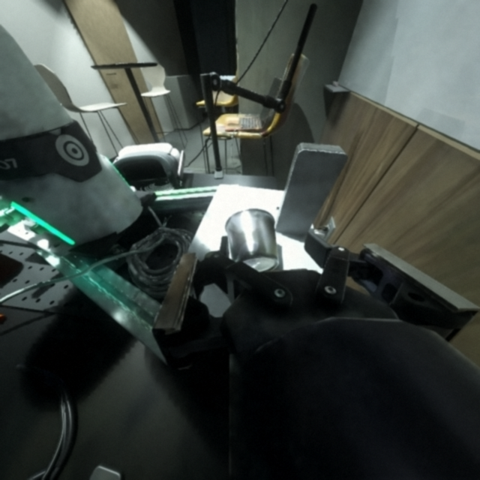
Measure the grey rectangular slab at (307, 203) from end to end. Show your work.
Real size ~ 12.8 cm
Edges: (298, 235), (324, 144)
Apparent size = sqrt((324 - 298)**2 + (235 - 144)**2) = 95 px
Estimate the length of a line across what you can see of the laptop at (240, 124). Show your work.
Real size ~ 24.2 cm
Edges: (225, 130), (267, 116)
Apparent size = sqrt((267 - 225)**2 + (130 - 116)**2) = 44 px
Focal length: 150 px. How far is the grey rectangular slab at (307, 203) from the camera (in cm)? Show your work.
Distance = focal length * real size / apparent size = 150 * 12.8 / 95 = 20.2 cm
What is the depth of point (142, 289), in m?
0.227
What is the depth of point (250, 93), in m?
0.387
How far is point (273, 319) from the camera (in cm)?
6.7
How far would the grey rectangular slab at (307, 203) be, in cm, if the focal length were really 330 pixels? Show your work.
Distance = focal length * real size / apparent size = 330 * 12.8 / 95 = 44.5 cm
